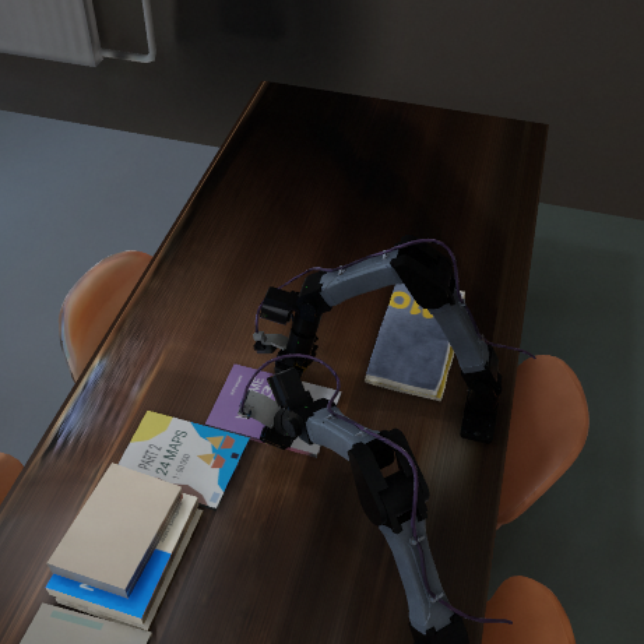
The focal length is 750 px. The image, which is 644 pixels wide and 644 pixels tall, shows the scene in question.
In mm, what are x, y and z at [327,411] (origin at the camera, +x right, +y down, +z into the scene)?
(9, 157, 1301)

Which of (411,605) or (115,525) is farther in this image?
(115,525)

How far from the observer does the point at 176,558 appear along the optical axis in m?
1.38

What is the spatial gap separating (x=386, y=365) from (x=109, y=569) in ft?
2.56

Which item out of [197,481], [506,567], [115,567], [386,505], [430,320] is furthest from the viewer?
[506,567]

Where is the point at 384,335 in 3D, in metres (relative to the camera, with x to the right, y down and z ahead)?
(0.149, 0.036, 1.815)

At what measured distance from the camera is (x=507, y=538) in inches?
89.78

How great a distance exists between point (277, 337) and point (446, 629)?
0.74 meters

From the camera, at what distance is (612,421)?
8.608ft

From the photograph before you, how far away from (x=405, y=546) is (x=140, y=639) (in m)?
0.52

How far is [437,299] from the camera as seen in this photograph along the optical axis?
1.44 metres

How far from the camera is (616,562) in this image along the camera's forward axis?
88.27 inches

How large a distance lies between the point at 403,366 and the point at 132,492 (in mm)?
692

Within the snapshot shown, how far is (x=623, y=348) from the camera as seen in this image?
2.87m

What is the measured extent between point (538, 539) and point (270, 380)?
1.29 m

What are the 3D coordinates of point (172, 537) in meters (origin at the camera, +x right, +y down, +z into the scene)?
(-0.284, 0.408, 1.374)

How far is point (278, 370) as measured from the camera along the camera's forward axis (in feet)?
5.36

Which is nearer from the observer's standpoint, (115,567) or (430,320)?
(115,567)

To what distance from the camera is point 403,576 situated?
1.17m

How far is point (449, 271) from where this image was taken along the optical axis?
146.6 cm

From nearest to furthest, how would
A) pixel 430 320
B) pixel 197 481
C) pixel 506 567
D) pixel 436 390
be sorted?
pixel 197 481 → pixel 436 390 → pixel 430 320 → pixel 506 567

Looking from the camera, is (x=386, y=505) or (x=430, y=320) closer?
(x=386, y=505)

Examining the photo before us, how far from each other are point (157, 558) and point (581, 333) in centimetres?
207.5
